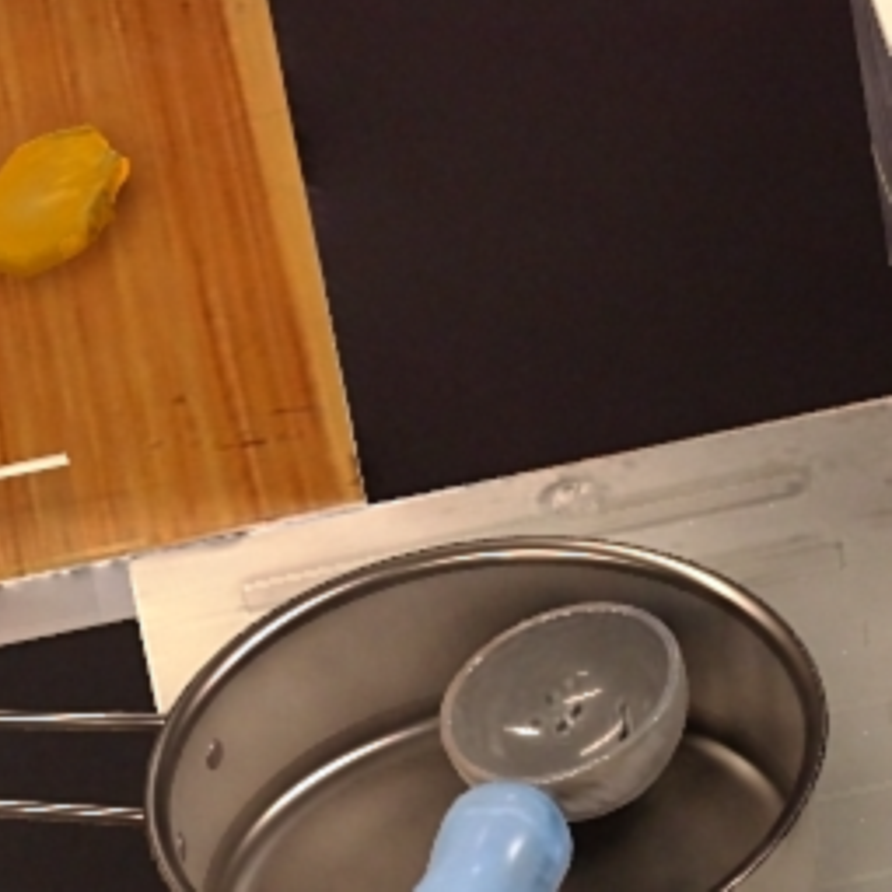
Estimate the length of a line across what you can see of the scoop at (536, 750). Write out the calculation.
True size ≈ 3.3 cm
Endpoints: (441, 736), (662, 769)
Apparent size = √((662 - 441)² + (769 - 736)²) = 223 px
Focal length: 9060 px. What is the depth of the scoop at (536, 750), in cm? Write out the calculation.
Depth = focal length · true size / apparent size = 9060 · 3.3 / 223 = 134.1 cm
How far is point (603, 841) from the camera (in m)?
1.30
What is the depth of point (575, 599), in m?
1.32
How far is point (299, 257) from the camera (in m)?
1.43
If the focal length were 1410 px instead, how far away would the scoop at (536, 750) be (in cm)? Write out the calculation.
Depth = focal length · true size / apparent size = 1410 · 3.3 / 223 = 20.9 cm
